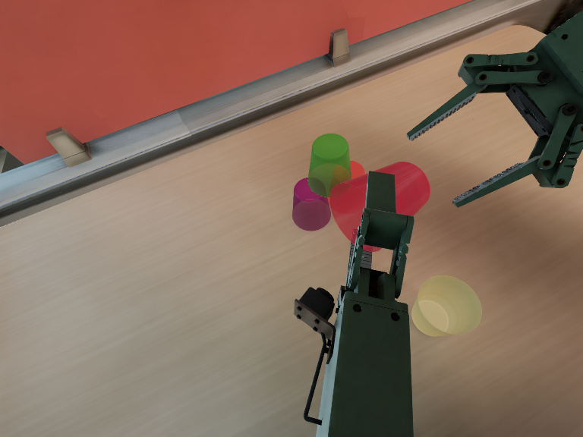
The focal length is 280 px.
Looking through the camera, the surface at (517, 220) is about 20.2 inches away.
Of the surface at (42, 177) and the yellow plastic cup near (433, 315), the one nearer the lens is the yellow plastic cup near (433, 315).
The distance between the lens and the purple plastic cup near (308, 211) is 19.7 inches.
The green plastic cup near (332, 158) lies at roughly 16.5 inches from the camera.
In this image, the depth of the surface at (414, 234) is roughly 20.5 inches.
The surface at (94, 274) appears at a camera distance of 21.5 inches.
